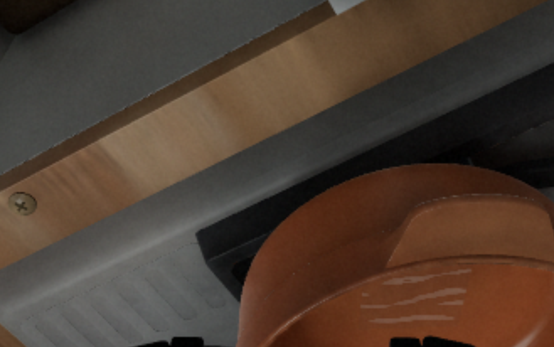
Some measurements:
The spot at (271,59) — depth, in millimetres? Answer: 192 millimetres
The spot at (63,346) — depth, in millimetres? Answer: 234 millimetres
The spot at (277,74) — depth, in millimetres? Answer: 195 millimetres
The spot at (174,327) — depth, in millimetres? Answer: 230 millimetres
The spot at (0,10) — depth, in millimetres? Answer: 325 millimetres
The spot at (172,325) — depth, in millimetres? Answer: 229 millimetres
